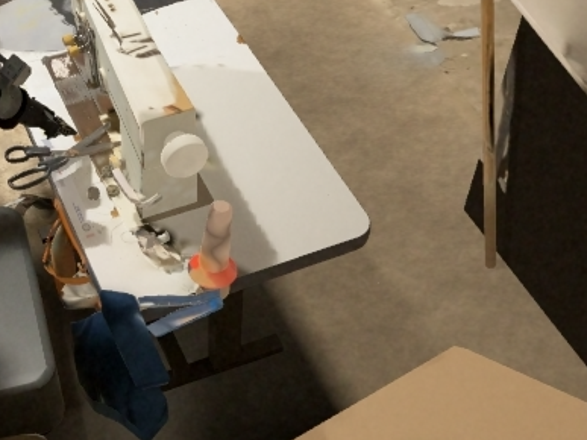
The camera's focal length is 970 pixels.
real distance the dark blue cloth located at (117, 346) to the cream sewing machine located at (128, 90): 1.4 ft
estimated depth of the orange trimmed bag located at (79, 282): 5.7 ft
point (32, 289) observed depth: 7.4 ft
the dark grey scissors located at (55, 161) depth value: 5.9 ft
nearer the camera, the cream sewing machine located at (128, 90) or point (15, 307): the cream sewing machine located at (128, 90)
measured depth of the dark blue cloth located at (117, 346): 5.2 ft
